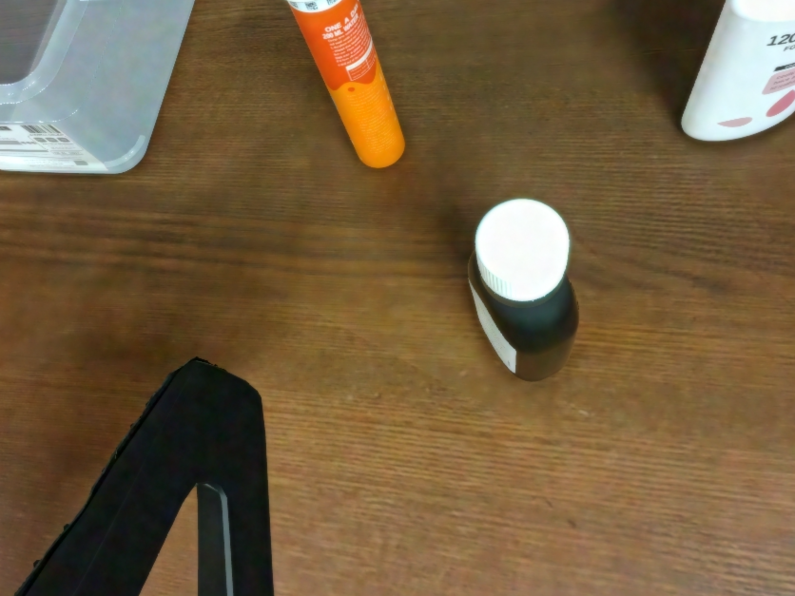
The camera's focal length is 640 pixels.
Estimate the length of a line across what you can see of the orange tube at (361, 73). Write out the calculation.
True size ≈ 2.6 cm
Edge pixels: (327, 88), (380, 66)
Size in pixels = √((380 - 327)² + (88 - 66)²) = 57 px
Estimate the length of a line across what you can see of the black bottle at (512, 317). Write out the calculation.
True size ≈ 4.3 cm
Edge pixels: (476, 308), (576, 334)
Size in pixels = √((576 - 476)² + (334 - 308)²) = 103 px
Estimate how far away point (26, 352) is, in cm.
35.9
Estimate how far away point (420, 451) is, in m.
0.295
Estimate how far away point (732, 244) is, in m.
0.303
